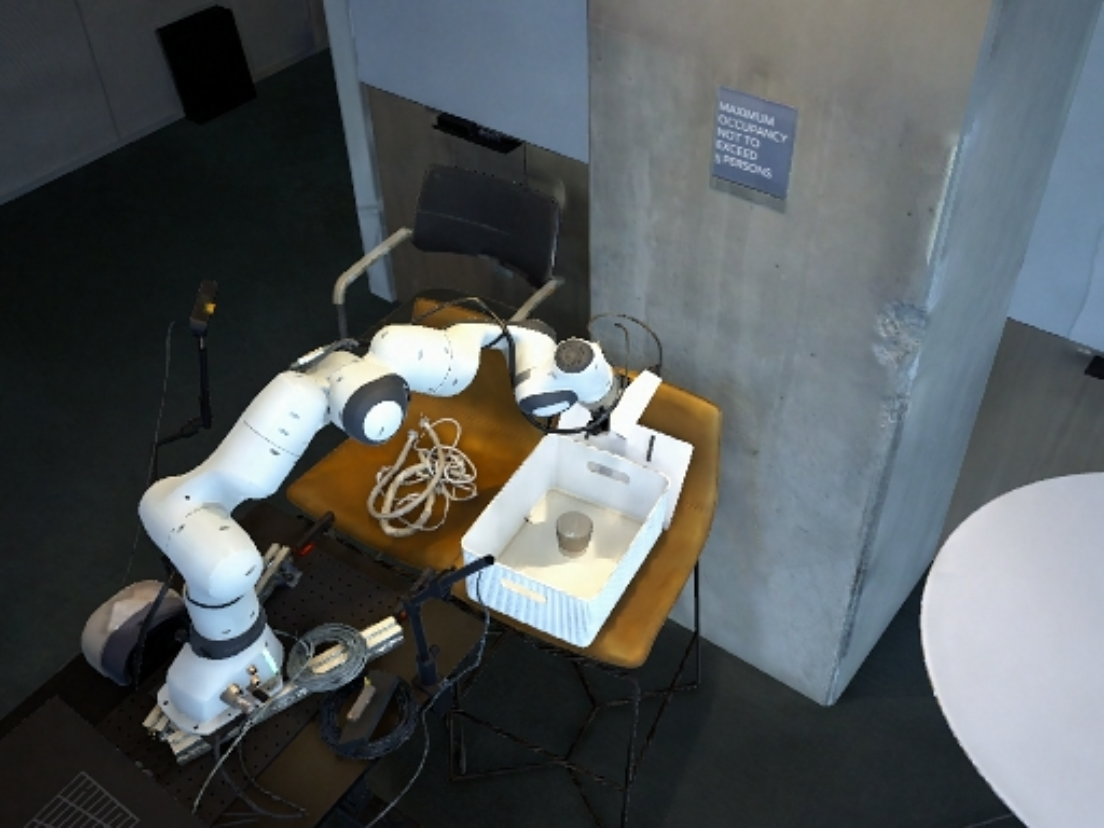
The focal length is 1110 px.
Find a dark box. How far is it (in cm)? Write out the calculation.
Position in the image: (365, 712)
Edges: (346, 750), (385, 673)
Span in the image = sqrt((385 - 346)**2 + (750 - 673)**2) = 86 px
Physical span ~ 14.9 cm
Depth = focal length * physical span / span in the image = 1110 * 14.9 / 86 = 192.3 cm
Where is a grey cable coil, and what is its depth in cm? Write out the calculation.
Position in the image: (348, 635)
Edges: (289, 676), (364, 639)
Span in the image = sqrt((364 - 289)**2 + (676 - 639)**2) = 84 px
Physical span ~ 14.1 cm
Depth = focal length * physical span / span in the image = 1110 * 14.1 / 84 = 186.3 cm
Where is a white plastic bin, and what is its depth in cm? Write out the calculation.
Position in the image: (527, 548)
Edges: (500, 491), (633, 577)
Span in the image = sqrt((633 - 500)**2 + (577 - 491)**2) = 158 px
Physical span ~ 31.9 cm
Depth = focal length * physical span / span in the image = 1110 * 31.9 / 158 = 224.1 cm
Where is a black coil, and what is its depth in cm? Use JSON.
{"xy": [330, 706], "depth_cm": 194.4}
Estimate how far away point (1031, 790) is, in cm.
155.0
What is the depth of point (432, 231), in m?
3.361
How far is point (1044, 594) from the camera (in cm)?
181.0
